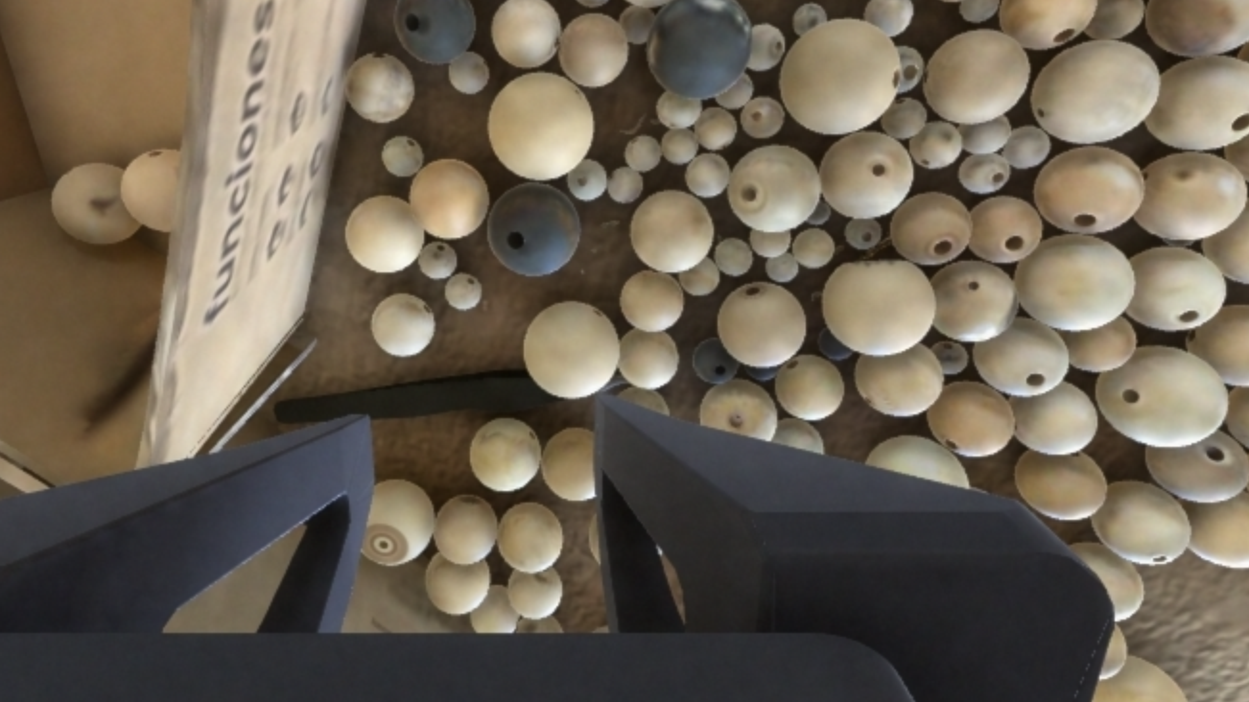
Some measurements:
Width-wise, the pale bead at (x=532, y=140) comes in at 1.1 inches.
The real width of the large bead at (x=766, y=204) is roughly 0.9 inches.
Going straight from the pale bead at (x=532, y=140) to the large bead at (x=766, y=204) covers 2.6 inches.
